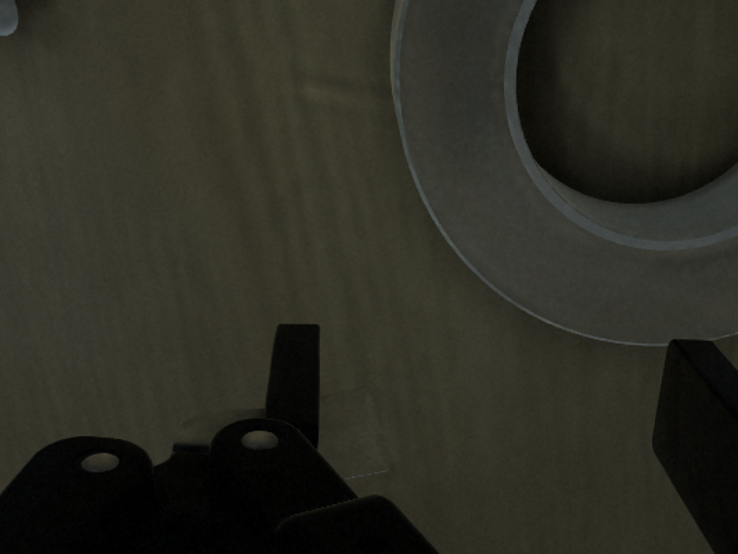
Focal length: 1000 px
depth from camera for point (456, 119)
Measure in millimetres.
231 millimetres
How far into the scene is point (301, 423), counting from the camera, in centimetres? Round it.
13 centimetres
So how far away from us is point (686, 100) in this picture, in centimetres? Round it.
26 centimetres
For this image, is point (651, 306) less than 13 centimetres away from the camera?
no
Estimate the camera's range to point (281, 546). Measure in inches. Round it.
4 inches
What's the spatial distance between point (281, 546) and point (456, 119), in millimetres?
148 millimetres
